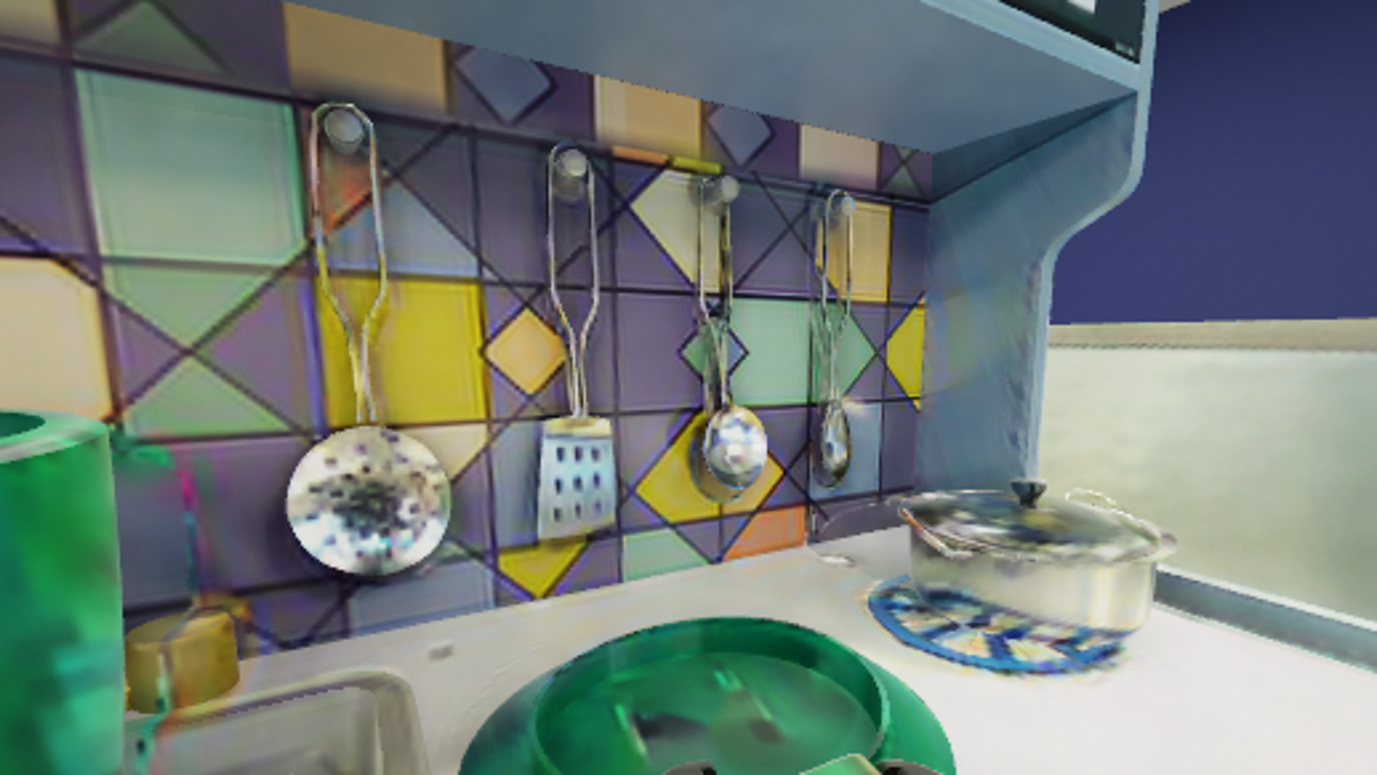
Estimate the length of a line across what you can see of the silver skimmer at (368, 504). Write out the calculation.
Real span ≈ 5.0 cm
Opposite edges: (368, 426), (368, 575)
Apparent span = 575 − 426 = 149 px
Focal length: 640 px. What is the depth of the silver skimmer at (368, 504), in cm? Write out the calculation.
Depth = focal length × real span ÷ apparent span = 640 × 5.0 ÷ 149 = 21.5 cm
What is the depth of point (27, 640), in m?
0.07
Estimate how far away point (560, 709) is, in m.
0.15
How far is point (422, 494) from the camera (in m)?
0.22
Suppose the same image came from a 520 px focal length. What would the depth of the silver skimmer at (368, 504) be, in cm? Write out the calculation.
Depth = focal length × real span ÷ apparent span = 520 × 5.0 ÷ 149 = 17.4 cm
